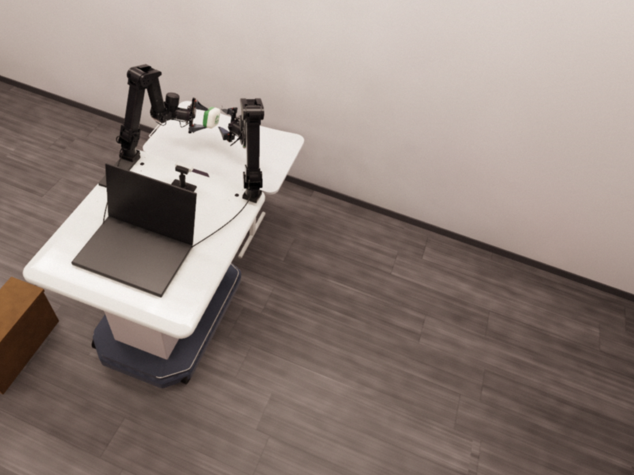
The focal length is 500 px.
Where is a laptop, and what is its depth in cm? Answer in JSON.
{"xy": [158, 223], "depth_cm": 197.9}
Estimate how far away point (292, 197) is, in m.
3.27
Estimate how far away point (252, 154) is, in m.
2.07
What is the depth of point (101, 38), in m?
3.09
